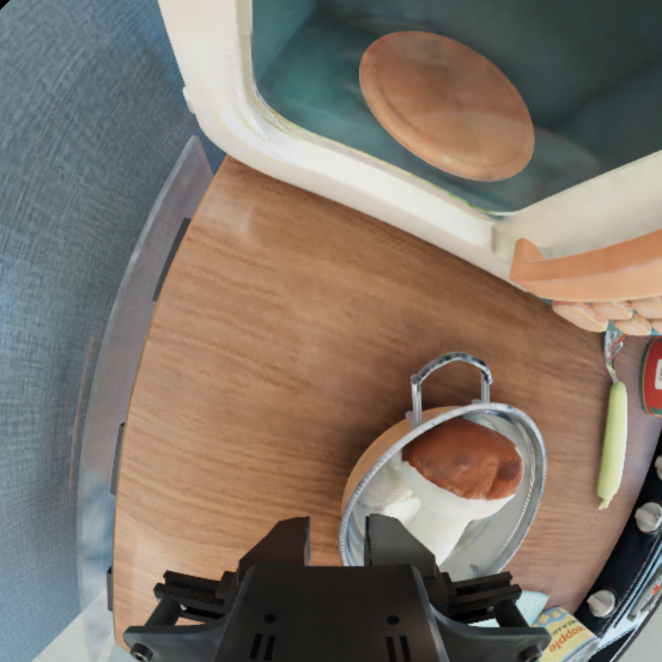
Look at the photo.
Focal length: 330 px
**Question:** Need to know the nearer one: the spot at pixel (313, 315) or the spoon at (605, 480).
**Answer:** spot at pixel (313, 315)

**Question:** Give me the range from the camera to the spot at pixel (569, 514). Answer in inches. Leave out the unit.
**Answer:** 6.3

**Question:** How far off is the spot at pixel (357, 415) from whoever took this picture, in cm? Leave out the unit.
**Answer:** 13.5

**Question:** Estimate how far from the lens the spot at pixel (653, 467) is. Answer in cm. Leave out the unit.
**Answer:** 17.4

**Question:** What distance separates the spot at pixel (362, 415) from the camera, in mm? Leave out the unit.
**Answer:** 135

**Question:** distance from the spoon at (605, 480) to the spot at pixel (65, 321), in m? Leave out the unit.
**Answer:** 0.351

